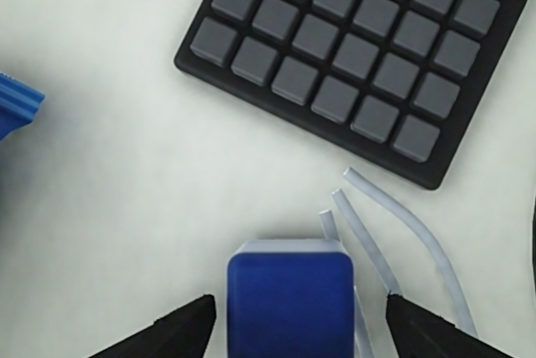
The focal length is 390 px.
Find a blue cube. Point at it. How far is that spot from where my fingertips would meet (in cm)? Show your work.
Where the fingertips would meet: at (301, 302), depth ~ 15.1 cm
Blue cube: at (289, 288), depth ~ 13.6 cm
Forward = object depth - fingertip depth = 13.6 - 15.1 = -1.5 cm
Right of the fingertips ~ -0.4 cm
Down from the fingertips ~ -1.0 cm
Straight-line distance = sqrt(forward**2 + right**2 + down**2) = sqrt((-1.5)**2 + (-0.4)**2 + (-1.0)**2) = 1.8 cm
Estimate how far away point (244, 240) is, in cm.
17.8
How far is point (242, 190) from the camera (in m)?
0.179
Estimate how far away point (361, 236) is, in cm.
17.3
